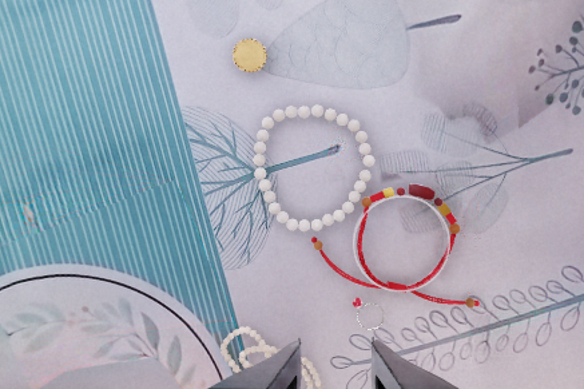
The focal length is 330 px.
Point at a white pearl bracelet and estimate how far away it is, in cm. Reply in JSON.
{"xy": [349, 207], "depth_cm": 20.2}
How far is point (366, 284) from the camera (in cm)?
20.8
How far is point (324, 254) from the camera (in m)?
0.21
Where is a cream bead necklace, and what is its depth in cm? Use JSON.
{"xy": [247, 349], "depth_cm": 21.0}
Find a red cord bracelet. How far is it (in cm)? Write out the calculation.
Position in the image: (425, 193)
Endpoints: (391, 291), (415, 183)
Size in pixels = sqrt((415 - 391)**2 + (291 - 183)**2) = 111 px
True size ~ 6.8 cm
Depth = focal length * true size / size in pixels = 330 * 6.8 / 111 = 20.2 cm
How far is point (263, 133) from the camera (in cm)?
19.9
